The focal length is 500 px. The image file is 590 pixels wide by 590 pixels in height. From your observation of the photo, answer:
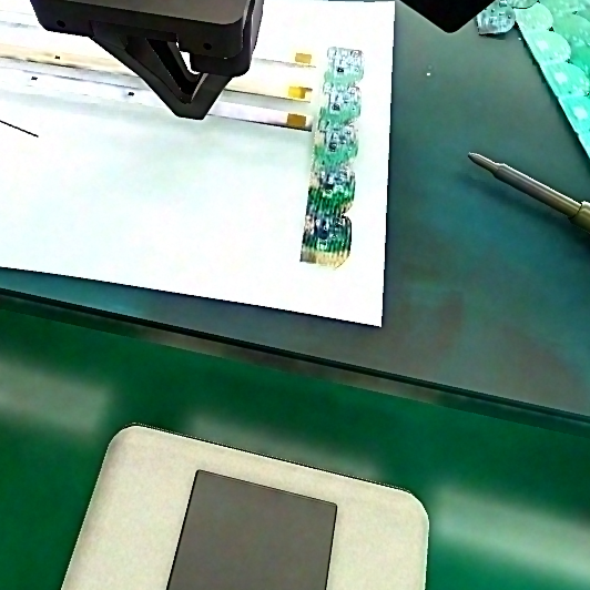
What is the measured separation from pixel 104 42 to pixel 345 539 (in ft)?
2.29

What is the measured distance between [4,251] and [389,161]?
19.5 cm

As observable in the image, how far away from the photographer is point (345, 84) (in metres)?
0.27

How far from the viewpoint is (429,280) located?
24.4 cm

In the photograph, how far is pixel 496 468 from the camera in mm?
972

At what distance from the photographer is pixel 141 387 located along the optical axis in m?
0.94

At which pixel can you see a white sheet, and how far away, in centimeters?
(114, 227), 23.1 centimeters

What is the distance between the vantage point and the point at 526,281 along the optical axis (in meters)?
0.25

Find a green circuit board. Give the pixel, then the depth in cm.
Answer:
[339, 109], 26.6 cm

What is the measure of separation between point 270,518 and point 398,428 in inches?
13.62

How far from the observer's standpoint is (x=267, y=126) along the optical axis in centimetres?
26.0

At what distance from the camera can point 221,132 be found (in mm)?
255

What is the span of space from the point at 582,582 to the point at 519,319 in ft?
2.95

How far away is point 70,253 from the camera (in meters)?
0.23

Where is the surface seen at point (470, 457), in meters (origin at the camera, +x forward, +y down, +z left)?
(0.972, 0.278, -0.309)

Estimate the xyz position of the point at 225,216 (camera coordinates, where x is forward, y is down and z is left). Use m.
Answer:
(0.240, -0.040, 0.035)
